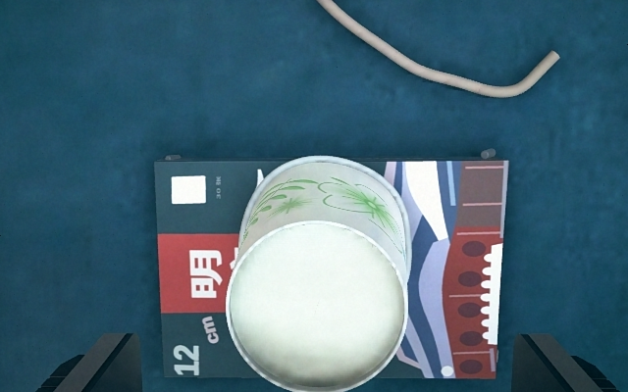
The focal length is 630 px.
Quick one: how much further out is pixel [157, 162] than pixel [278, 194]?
0.04 m.

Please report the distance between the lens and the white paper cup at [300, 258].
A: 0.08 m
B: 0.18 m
B

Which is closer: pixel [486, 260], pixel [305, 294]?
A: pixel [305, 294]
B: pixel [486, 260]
A

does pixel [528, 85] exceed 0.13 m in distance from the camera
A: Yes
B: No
A

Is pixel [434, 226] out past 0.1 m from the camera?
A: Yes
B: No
A

